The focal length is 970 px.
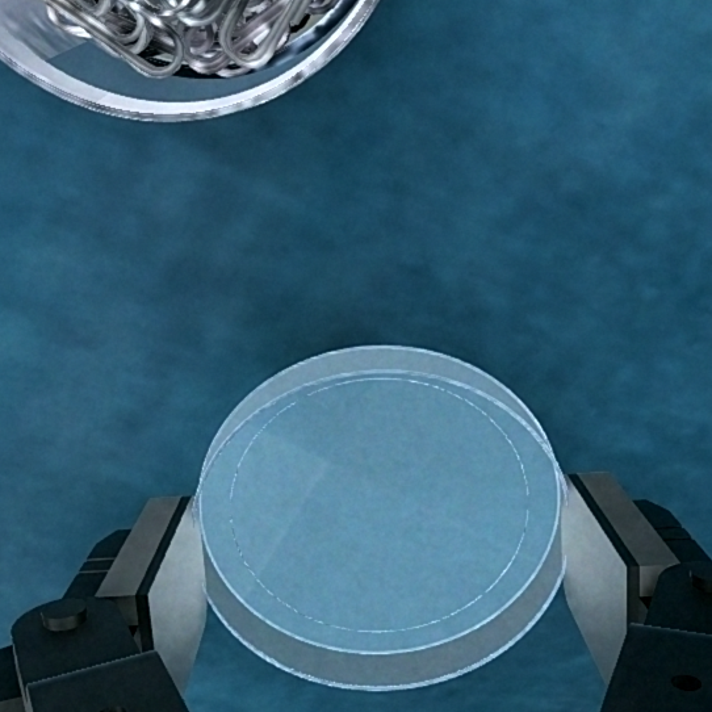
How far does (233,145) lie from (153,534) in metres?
0.063

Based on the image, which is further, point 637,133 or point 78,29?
point 637,133

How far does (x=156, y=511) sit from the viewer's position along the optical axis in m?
0.144

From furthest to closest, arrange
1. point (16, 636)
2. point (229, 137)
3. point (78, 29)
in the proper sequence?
point (229, 137), point (78, 29), point (16, 636)

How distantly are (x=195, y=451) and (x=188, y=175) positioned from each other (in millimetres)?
52

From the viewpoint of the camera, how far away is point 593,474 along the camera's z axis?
14.9cm

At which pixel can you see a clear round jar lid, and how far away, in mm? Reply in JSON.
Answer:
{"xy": [405, 459], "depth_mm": 156}

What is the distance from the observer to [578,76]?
15.2 cm

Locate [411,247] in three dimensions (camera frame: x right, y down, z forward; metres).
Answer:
(0.009, -0.018, 0.163)

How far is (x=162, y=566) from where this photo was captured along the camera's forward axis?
0.126 m

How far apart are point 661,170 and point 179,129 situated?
0.078 meters

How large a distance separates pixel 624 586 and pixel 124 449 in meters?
0.097

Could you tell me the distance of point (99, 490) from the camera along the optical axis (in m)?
0.182

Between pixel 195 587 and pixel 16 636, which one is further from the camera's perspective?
pixel 195 587

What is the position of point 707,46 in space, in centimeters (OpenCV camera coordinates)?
(5.5, -4.8, 15.1)

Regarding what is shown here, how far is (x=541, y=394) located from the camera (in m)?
0.175

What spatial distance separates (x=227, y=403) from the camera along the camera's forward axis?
175 millimetres

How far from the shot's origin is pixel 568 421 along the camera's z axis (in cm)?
17.7
